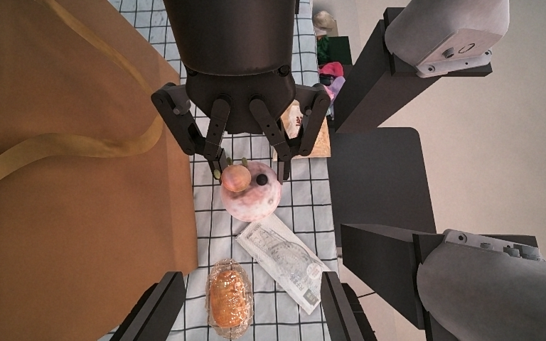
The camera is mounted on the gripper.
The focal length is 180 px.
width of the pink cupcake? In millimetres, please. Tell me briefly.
Best guess: 64 mm.
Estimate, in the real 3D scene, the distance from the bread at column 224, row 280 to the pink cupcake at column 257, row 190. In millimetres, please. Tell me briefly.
About 185 mm, straight-line.
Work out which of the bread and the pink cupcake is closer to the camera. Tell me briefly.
The pink cupcake is closer.
